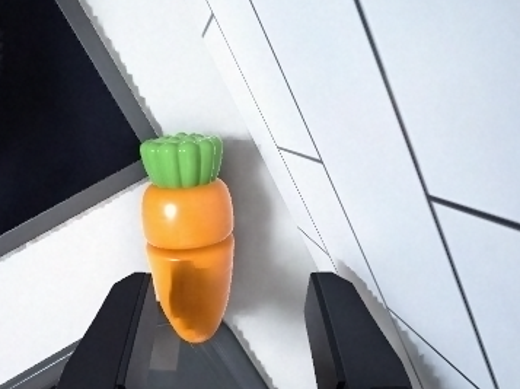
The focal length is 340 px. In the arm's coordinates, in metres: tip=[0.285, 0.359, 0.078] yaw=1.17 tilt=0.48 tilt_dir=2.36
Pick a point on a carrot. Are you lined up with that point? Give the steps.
Carrot: at (200, 293)
Where the gripper would land: (224, 275)
Error right in the picture: about -0.010 m
Error up in the picture: about -0.004 m
Picture right, in the arm's axes = (cos(yaw), sin(yaw)) = (cos(1.17), sin(1.17)) = (0.390, 0.921)
Picture up, in the arm's axes = (-sin(yaw), cos(yaw)) = (-0.921, 0.390)
Move = error right * picture right + error up * picture up = -0.010 * (0.390, 0.921) + (-0.004) * (-0.921, 0.390) = (0.000, -0.011) m
New position = tip + move = (0.285, 0.359) + (0.000, -0.011) = (0.285, 0.348) m
Length of the move = sqrt(0.000^2 + (-0.011)^2) = 0.011 m
Lined up (within 0.02 m)? 0.011 < 0.02, so yes
